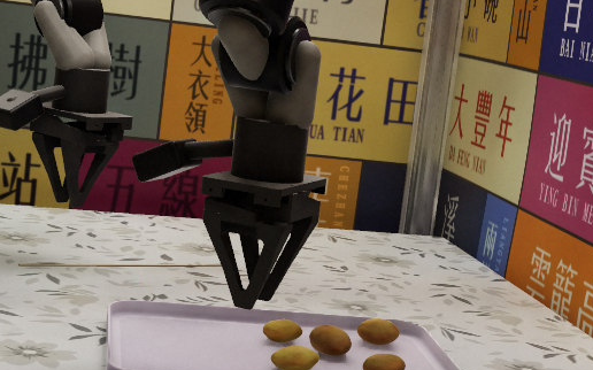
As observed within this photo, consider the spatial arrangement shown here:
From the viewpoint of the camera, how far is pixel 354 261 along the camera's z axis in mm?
1535

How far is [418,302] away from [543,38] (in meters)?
0.371

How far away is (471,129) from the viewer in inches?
67.11

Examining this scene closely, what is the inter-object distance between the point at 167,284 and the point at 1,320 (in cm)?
23.5

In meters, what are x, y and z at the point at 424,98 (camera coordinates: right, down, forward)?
(0.185, -0.125, 1.795)

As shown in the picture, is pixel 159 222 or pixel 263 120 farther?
pixel 159 222

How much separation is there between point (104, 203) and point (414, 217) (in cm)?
44.6

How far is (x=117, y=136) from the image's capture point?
130.6 cm

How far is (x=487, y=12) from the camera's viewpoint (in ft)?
5.517

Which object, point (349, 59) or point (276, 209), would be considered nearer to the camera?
point (276, 209)

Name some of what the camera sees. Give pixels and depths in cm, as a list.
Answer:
- olive (280,326): 112.7 cm

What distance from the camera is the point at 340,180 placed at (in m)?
1.812

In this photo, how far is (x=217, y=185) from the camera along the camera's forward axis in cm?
92.6

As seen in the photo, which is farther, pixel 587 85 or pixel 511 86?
pixel 511 86

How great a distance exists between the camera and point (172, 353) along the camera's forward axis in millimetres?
1068

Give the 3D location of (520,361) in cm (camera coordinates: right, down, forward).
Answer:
(21.2, 16.8, 118.3)

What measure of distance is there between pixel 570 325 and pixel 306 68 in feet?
1.884

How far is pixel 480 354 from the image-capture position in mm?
1190
